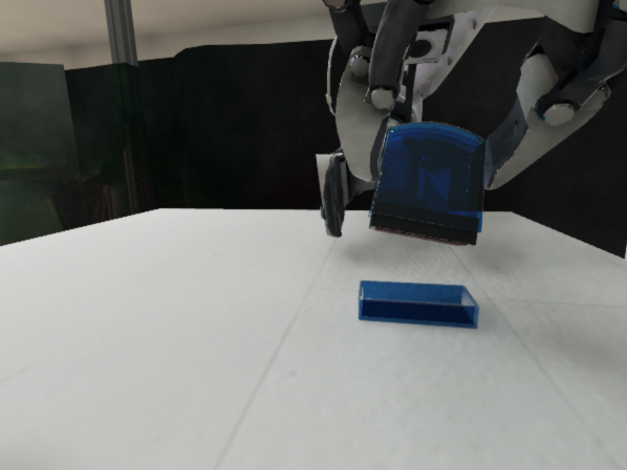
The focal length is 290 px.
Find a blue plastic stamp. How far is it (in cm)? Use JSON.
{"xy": [420, 155], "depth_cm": 13.6}
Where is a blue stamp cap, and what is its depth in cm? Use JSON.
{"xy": [400, 295], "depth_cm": 14.3}
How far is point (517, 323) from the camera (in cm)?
12.4
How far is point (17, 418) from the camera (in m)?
0.084
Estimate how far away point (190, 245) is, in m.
0.254
